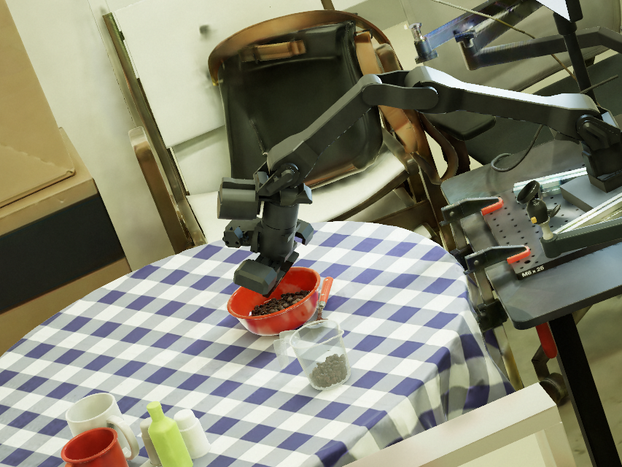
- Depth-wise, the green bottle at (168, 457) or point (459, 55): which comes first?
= green bottle at (168, 457)
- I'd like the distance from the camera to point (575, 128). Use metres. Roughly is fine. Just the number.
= 4.4
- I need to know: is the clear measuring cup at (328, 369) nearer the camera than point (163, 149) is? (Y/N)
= Y
